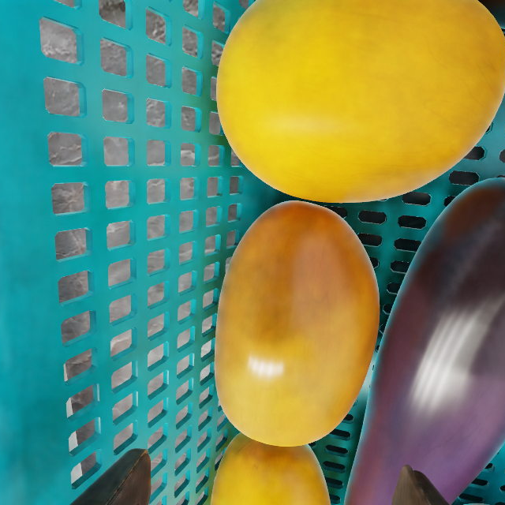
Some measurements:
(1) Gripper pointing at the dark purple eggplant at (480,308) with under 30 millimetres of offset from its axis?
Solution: No
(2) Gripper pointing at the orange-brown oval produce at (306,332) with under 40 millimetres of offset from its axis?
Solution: Yes
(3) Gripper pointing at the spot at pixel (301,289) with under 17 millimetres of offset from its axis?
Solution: No
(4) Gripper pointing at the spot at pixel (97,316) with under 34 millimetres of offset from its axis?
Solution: No
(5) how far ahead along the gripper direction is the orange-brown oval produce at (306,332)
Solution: About 0.036 metres
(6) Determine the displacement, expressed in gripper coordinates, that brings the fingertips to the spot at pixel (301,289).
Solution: Right by 0.007 metres, up by 0.030 metres and forward by 0.042 metres
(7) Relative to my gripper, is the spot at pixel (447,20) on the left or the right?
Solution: Right
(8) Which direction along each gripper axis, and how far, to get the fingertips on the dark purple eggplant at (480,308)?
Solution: Right by 0.058 metres, up by 0.029 metres and forward by 0.033 metres
